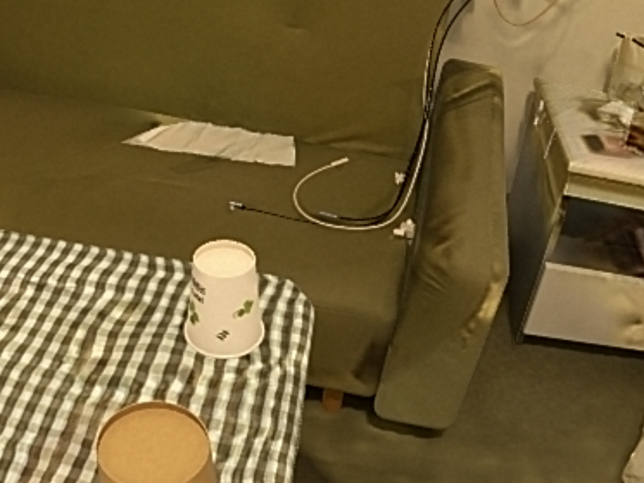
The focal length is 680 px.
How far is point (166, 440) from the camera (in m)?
0.40
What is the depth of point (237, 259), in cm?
57.5
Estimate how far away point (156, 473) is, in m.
0.38
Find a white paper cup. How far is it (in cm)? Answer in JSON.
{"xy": [213, 333], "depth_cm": 56.8}
